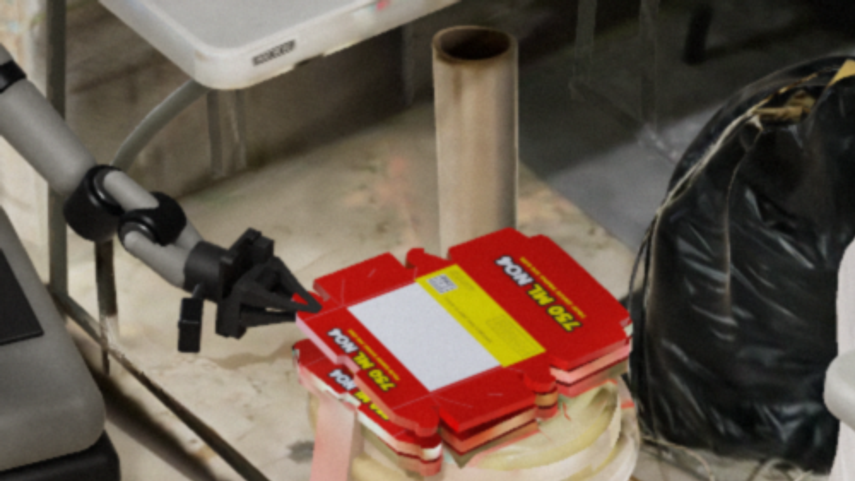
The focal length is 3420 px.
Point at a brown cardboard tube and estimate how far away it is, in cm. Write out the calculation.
Position in the image: (469, 74)
Opposite edges: (436, 142), (518, 142)
Size in pixels = 518 - 436 = 82 px
True size ≈ 9.9 cm
Depth = focal length × true size / size in pixels = 3420 × 9.9 / 82 = 412.9 cm
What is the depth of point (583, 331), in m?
3.53
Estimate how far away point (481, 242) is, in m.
3.61
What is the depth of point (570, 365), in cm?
349.1
